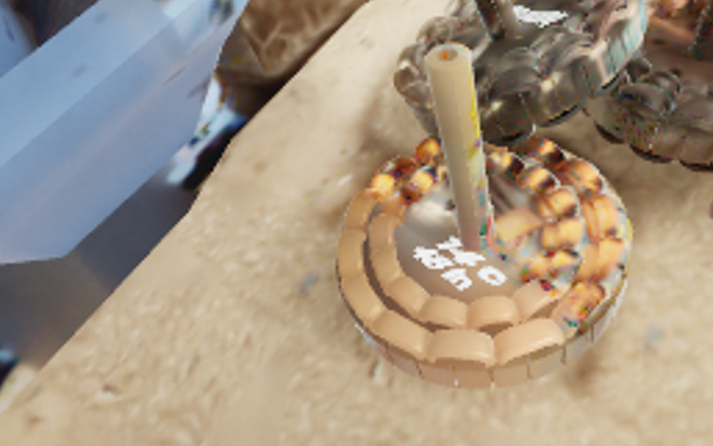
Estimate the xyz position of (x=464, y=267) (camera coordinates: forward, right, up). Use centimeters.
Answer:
(29.6, 6.8, -2.8)

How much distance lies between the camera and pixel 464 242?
0.30 meters

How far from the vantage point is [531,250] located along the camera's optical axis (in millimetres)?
289

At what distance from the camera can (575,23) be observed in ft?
0.99

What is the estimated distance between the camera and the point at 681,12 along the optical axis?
35.8 centimetres

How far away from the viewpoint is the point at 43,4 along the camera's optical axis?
16.91 inches

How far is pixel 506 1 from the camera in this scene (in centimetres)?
33.9

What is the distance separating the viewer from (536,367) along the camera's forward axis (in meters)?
0.25

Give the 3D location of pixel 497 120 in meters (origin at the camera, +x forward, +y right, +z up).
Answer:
(0.312, 0.090, 0.056)

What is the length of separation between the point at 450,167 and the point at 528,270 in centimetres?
7.4

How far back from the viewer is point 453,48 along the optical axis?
8.89 inches
